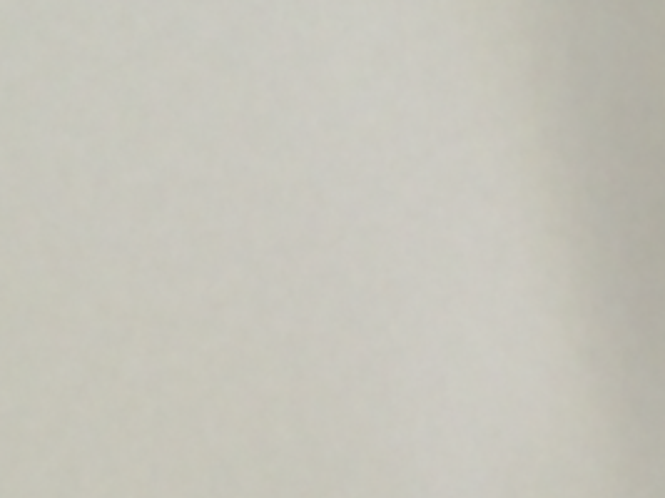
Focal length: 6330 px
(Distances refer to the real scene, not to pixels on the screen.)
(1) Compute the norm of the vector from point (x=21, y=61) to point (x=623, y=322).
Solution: Somewhere around 117 mm.
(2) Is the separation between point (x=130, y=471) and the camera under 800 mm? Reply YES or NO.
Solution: YES
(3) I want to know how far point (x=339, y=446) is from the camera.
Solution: Depth: 578 mm.
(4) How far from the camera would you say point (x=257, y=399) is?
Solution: 568 mm.
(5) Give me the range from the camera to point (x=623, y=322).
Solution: Close to 652 mm.
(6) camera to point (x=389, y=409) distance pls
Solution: 588 mm from the camera.
